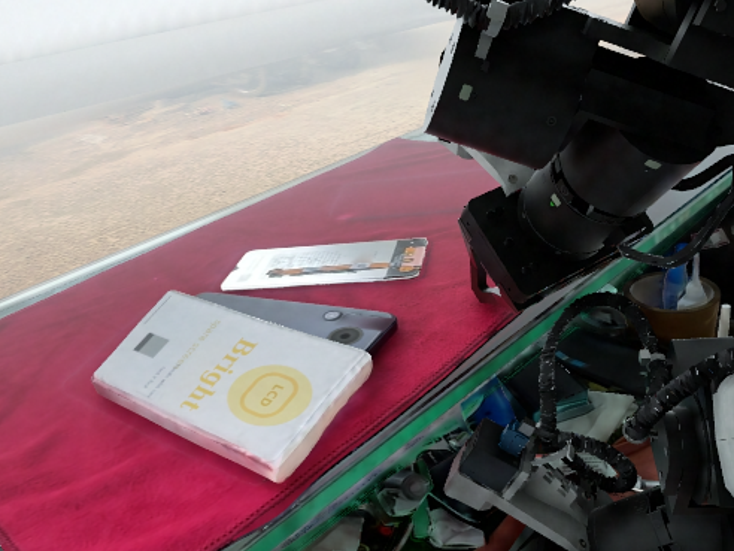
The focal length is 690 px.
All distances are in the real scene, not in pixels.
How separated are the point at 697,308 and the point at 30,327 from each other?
25.13 inches

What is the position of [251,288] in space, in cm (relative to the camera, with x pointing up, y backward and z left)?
(-1.1, -55.5, 9.2)

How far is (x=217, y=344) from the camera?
0.434 m

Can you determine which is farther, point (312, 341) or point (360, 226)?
point (360, 226)

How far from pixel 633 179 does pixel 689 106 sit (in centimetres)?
3.8

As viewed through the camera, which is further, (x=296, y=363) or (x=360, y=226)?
(x=360, y=226)

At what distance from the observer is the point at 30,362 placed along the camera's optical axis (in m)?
0.502

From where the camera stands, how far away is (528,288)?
14.86 inches

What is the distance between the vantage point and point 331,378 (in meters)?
0.382

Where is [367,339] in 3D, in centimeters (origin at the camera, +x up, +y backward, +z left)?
(-4.1, -44.1, -0.1)

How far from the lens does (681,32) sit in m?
0.271

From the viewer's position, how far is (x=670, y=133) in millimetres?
296

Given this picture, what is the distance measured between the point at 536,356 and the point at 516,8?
1.693ft

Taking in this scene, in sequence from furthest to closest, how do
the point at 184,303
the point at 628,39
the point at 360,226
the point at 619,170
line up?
1. the point at 360,226
2. the point at 184,303
3. the point at 619,170
4. the point at 628,39

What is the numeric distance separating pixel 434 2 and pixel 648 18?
112 millimetres

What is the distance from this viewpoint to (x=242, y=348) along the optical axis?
0.425m

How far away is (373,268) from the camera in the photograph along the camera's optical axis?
0.548 meters
